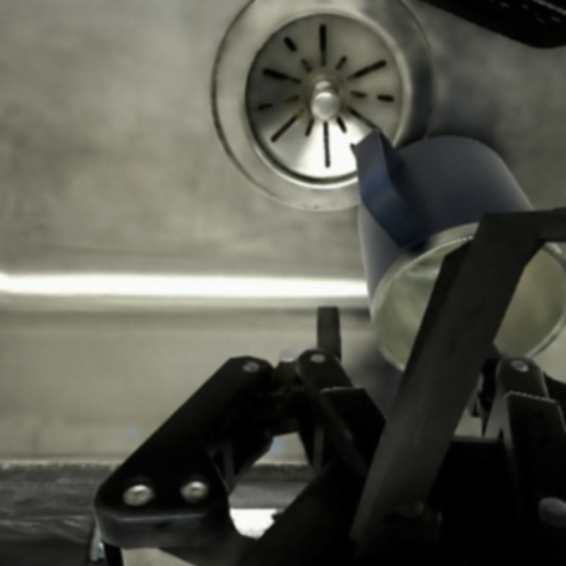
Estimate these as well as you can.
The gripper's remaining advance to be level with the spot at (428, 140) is 10.5 cm.
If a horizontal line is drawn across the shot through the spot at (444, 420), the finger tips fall above it.
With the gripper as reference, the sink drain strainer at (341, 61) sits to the left.
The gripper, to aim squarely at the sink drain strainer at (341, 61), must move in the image up.
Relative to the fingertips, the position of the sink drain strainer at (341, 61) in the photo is higher.
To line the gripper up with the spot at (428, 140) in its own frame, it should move 3.0 cm to the right and 6.0 cm up.
